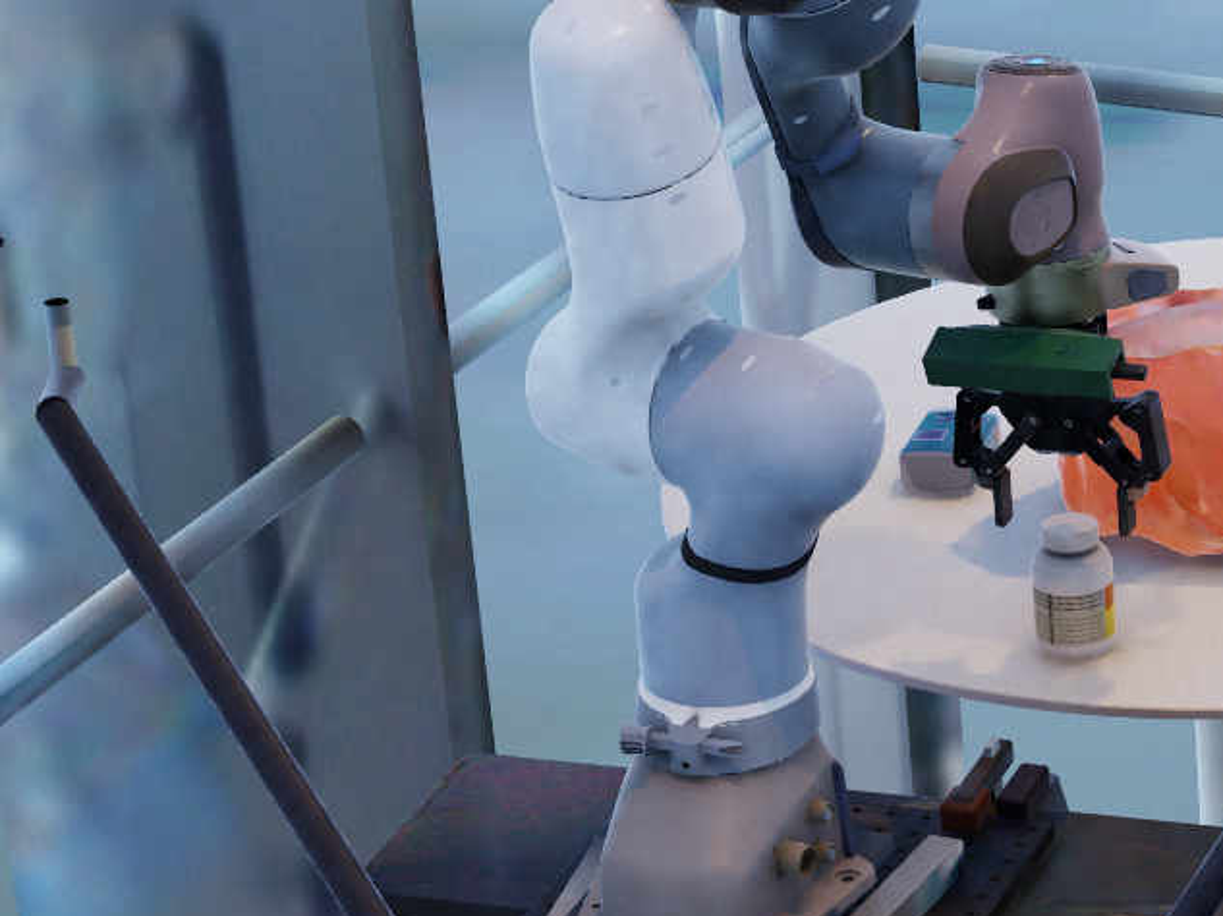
Would the short wide supplement bottle at (1077, 623) make it through a 0.4 feet-wide passage?

yes

From where this photo was taken, how far away is the short wide supplement bottle at (1077, 623)? Give it in feet.

approx. 12.2 feet

